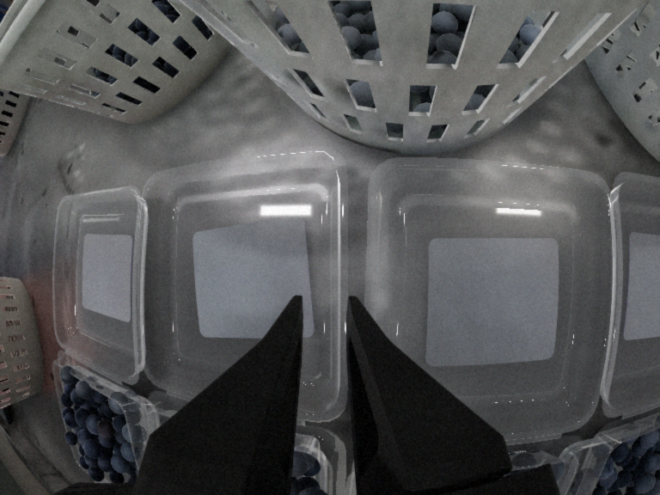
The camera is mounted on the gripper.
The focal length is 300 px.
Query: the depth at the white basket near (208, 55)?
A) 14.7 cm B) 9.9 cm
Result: A) 14.7 cm
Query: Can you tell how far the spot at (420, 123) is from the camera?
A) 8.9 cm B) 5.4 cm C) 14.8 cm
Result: A) 8.9 cm
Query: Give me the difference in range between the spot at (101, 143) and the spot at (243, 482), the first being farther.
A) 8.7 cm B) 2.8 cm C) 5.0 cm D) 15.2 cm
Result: D) 15.2 cm
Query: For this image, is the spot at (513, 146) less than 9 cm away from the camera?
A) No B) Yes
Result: A) No
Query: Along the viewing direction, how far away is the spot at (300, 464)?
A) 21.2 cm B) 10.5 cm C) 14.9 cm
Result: B) 10.5 cm
